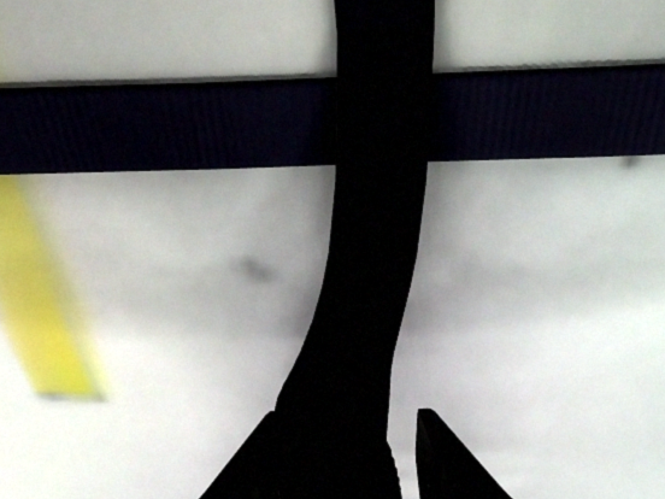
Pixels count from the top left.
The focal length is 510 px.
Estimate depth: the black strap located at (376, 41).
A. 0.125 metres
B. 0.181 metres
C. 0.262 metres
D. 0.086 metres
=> D
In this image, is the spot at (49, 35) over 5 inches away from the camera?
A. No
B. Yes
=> A
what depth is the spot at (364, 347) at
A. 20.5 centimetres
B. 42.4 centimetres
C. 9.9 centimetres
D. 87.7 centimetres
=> C
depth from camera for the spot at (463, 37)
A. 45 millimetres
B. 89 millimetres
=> B
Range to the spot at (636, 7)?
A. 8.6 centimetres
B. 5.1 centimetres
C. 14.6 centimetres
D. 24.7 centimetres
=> A
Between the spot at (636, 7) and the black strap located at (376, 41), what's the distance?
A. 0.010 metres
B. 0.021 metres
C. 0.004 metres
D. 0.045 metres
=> D
